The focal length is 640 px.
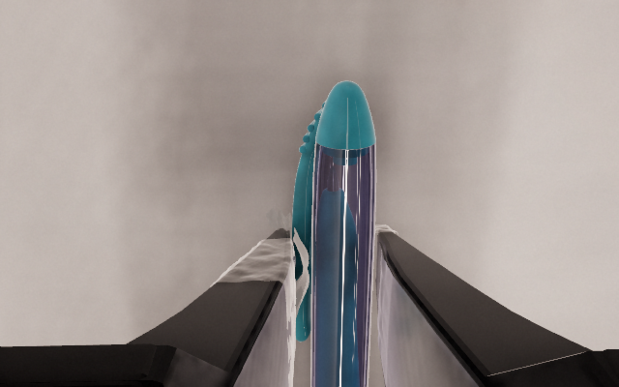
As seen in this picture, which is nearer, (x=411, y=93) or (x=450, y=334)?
(x=450, y=334)

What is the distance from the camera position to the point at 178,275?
0.535 feet

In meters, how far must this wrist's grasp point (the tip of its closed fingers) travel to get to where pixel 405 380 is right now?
0.040

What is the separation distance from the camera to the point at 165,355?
4.7 cm

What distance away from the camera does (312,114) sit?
14.8 centimetres

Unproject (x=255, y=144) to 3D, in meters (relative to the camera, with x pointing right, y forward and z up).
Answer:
(-0.013, 0.151, 0.012)

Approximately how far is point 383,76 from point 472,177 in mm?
33

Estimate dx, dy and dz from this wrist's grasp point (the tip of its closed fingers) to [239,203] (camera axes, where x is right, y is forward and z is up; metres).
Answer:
(-0.022, 0.030, 0.010)

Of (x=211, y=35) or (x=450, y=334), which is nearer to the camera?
(x=450, y=334)

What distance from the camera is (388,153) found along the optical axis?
15.2 centimetres

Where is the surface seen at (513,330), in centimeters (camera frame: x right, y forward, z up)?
(2.4, 7.6, -1.6)

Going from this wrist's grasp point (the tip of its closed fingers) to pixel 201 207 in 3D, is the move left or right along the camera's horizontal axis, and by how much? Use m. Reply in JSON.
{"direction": "left", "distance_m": 0.031}

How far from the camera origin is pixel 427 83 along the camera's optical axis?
0.479ft

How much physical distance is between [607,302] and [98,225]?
0.133 meters

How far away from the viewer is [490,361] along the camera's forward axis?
68 millimetres

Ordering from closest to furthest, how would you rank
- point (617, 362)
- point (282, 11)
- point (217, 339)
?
1. point (617, 362)
2. point (217, 339)
3. point (282, 11)

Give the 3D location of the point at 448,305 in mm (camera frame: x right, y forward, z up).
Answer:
(18, 84, -15)

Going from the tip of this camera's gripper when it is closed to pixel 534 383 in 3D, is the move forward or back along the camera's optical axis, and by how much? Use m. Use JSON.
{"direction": "back", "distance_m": 0.072}

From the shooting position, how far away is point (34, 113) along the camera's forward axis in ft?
0.484

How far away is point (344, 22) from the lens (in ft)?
0.462

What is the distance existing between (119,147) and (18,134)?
0.92 inches

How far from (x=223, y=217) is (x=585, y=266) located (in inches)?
3.67

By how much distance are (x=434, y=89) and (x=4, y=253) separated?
0.113 meters

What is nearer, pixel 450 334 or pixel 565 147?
pixel 450 334

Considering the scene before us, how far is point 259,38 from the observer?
14.2 cm

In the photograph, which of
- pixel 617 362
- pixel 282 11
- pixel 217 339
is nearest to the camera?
pixel 617 362

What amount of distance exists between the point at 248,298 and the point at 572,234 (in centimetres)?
10.4
